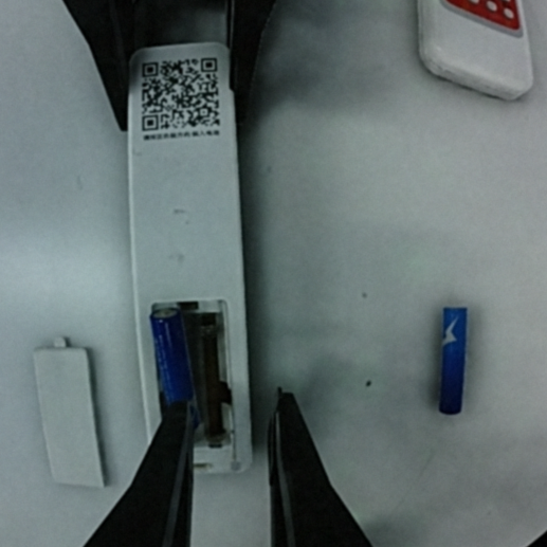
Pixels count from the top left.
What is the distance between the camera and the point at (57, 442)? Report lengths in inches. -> around 5.5 inches
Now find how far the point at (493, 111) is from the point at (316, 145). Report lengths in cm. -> around 8.8 centimetres
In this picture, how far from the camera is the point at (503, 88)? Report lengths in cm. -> around 14.5 centimetres
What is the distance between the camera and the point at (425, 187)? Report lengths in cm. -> around 15.4 centimetres
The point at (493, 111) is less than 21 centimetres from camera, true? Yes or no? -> yes
